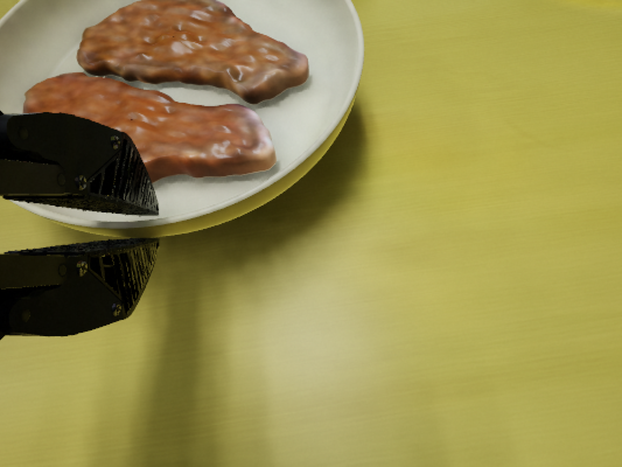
Prompt: What's the spatial distance between the point at (439, 207) and the point at (484, 193)? [centimeters]
Response: 2.9 cm

Prompt: Which sits in front relative to the camera, the point at (439, 207) or the point at (567, 426)?
Response: The point at (567, 426)

Prompt: Checking: how far is the point at (253, 302) from my camera right now? [centimeters]
Response: 22.3 cm

Prompt: I want to know how far the point at (260, 51) is from the point at (253, 302). [centimeters]
Response: 14.1 cm

Prompt: which one closer to camera, the point at (484, 193) or the point at (238, 144)?
Response: The point at (238, 144)

Prompt: Distance of the point at (260, 51) from the lens? [centimeters]
Response: 23.5 cm

Prompt: Using depth, how far is the point at (567, 426) from the point at (272, 360)? [centimeters]
Response: 14.1 cm

Prompt: Determine whether the point at (272, 360) is positioned at a distance of less than 40 cm from the camera. (yes/no)
Response: Yes

